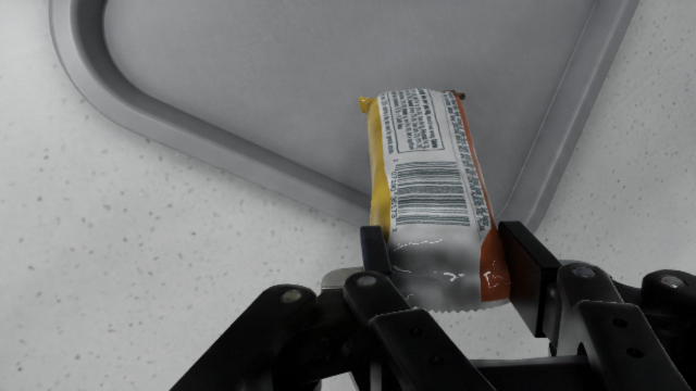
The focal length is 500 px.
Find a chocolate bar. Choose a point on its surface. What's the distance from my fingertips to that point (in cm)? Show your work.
Where the fingertips would meet: pixel (437, 248), depth ~ 17.1 cm
Chocolate bar: pixel (415, 141), depth ~ 19.2 cm
Ahead = object depth - fingertip depth = 19.2 - 17.1 = 2.1 cm
Right of the fingertips ~ -0.5 cm
Down from the fingertips ~ -3.9 cm
Total distance = sqrt(ahead**2 + right**2 + down**2) = sqrt(2.1**2 + (-0.5)**2 + (-3.9)**2) = 4.5 cm
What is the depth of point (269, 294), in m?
0.117
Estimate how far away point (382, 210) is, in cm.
17.1
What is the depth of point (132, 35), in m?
0.253
